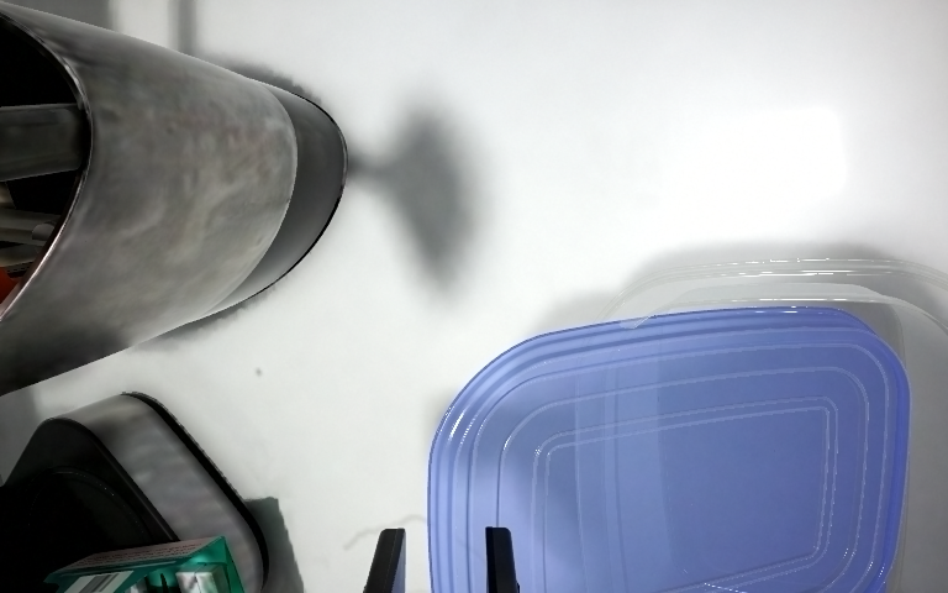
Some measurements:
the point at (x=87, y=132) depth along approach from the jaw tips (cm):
1.5
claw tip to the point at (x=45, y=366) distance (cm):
14.3
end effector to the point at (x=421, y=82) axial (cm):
12.8
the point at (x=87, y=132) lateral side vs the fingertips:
left
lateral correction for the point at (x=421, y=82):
left
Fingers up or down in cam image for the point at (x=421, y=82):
up
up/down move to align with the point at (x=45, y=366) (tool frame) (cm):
up 3.8
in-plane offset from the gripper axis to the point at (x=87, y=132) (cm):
left 8.9, up 10.8
